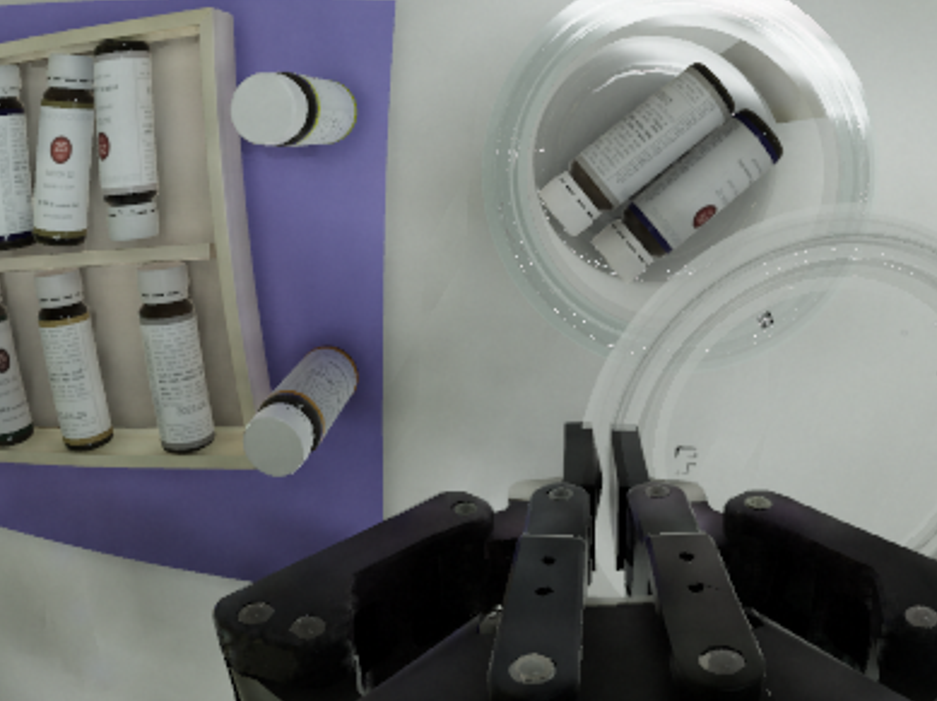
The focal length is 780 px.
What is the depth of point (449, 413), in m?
0.312
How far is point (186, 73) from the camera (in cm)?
28.2
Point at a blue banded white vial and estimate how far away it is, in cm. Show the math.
Pixel: (697, 193)
Edges: (636, 239), (768, 127)
Apparent size = √((768 - 636)² + (239 - 127)²) = 173 px
True size ≈ 6.4 cm
Distance = focal length · true size / apparent size = 780 · 6.4 / 173 = 28.9 cm
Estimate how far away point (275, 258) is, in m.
0.297
